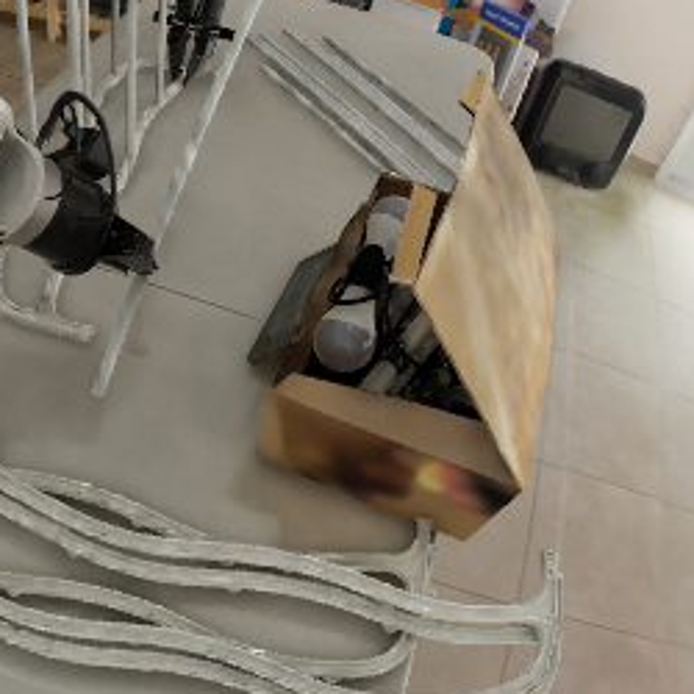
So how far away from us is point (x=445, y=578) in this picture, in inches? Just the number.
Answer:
53.8
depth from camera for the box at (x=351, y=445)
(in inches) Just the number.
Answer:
23.0
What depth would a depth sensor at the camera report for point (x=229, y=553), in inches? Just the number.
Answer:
21.5
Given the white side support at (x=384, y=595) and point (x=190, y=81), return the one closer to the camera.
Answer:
white side support at (x=384, y=595)
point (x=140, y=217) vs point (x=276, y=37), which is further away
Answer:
point (x=276, y=37)
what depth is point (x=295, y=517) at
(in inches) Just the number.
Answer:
24.9
